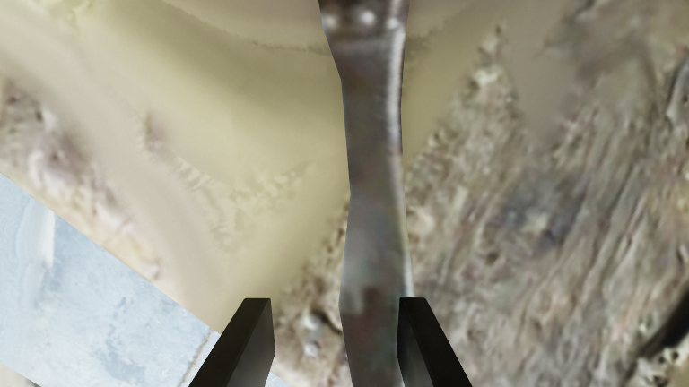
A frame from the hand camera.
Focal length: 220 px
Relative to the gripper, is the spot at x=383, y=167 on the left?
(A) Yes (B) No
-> B
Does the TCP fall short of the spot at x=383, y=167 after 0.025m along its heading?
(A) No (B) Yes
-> A
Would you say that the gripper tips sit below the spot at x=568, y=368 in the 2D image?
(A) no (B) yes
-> A
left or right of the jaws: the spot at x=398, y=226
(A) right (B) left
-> A
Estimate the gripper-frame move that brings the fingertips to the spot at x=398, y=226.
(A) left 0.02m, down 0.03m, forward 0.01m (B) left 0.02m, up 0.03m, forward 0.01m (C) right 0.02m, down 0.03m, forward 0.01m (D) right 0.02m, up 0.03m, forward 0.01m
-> D
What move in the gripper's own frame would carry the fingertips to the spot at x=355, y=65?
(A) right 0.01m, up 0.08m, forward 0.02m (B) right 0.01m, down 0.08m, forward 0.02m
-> A
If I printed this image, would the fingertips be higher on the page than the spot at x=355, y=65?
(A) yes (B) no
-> B
